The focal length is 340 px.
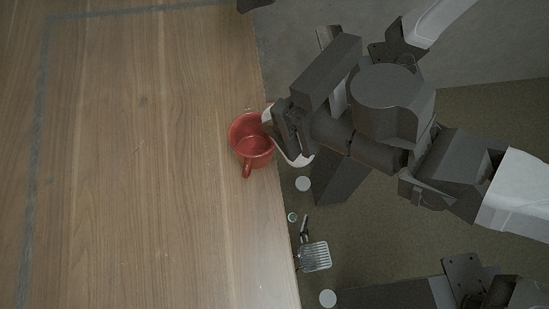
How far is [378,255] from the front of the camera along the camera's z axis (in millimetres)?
1478

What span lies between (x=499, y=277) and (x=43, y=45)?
100.9 centimetres

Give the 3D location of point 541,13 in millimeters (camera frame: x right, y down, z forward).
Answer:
(1093, -575, 1404)

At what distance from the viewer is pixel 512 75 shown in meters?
1.814

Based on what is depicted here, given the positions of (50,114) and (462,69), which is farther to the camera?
(462,69)

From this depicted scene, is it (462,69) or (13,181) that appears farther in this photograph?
(462,69)

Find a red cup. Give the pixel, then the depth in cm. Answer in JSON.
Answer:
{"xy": [261, 146], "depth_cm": 70.3}

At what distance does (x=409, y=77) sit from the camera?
30.5cm

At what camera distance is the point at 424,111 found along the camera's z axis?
0.962 ft

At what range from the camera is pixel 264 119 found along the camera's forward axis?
0.495m

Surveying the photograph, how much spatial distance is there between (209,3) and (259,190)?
502mm

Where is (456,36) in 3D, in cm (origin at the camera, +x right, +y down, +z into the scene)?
(77.4, -50.0, 145.9)

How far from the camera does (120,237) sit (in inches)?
24.66

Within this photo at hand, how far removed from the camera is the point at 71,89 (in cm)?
74.6

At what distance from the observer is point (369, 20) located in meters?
1.298

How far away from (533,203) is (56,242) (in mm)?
704

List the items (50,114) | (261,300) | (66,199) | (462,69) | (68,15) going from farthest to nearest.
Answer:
(462,69)
(68,15)
(50,114)
(66,199)
(261,300)

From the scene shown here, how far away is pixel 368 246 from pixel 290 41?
0.923 meters
